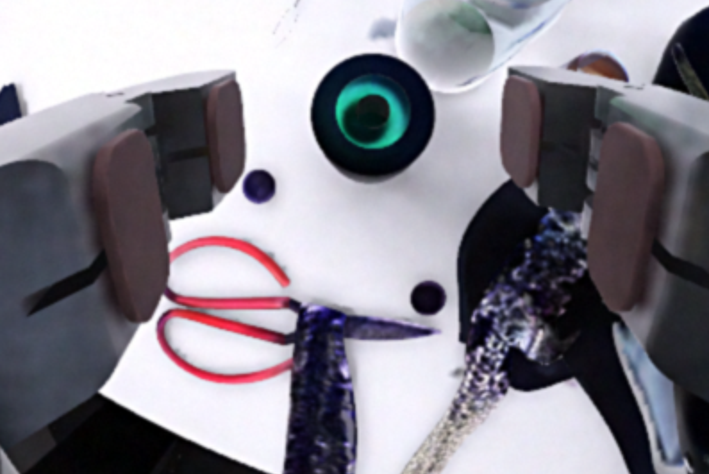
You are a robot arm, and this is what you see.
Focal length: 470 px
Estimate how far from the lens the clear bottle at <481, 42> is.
The depth is 171 mm.
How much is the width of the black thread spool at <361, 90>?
About 47 mm across.
